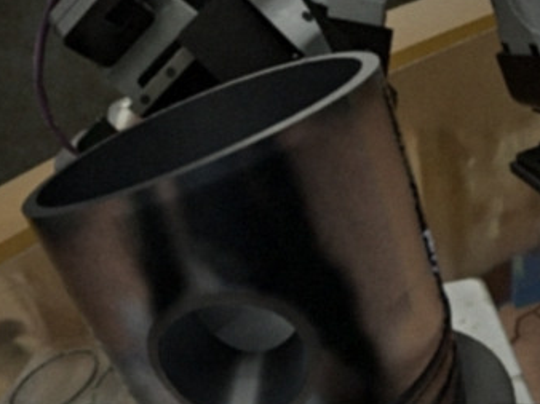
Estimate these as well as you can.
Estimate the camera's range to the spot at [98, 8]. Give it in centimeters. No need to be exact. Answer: 25 cm
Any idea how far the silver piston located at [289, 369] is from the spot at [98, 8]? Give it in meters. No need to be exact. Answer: 0.20 m
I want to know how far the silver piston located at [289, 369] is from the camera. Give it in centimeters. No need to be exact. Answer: 13 cm
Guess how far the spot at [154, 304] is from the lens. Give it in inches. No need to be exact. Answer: 4 in
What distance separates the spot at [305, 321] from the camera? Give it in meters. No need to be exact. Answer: 0.12 m
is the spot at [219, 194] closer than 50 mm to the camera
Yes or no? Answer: no
